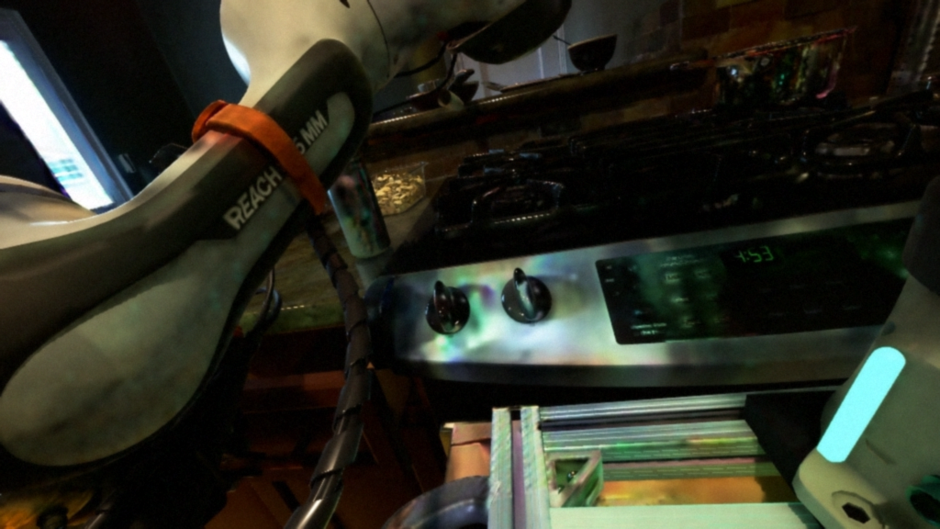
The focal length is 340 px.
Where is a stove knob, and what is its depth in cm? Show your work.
Location: (442, 309)
Edge pixels: (438, 334), (457, 288)
Apparent size = sqrt((457 - 438)^2 + (334 - 288)^2) = 50 px
Physical size: about 5.0 cm
Distance from the camera = focal length * physical size / apparent size = 340 * 5.0 / 50 = 34.0 cm
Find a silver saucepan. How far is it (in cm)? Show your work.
Location: (767, 77)
Edge pixels: (764, 45), (777, 106)
Apparent size = sqrt((777 - 764)^2 + (106 - 45)^2) = 62 px
Physical size: about 9.7 cm
Distance from the camera = focal length * physical size / apparent size = 340 * 9.7 / 62 = 53.2 cm
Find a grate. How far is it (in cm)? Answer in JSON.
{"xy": [478, 163], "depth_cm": 67.6}
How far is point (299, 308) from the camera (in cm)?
38.7
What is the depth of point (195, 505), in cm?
20.3
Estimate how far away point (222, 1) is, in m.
0.22
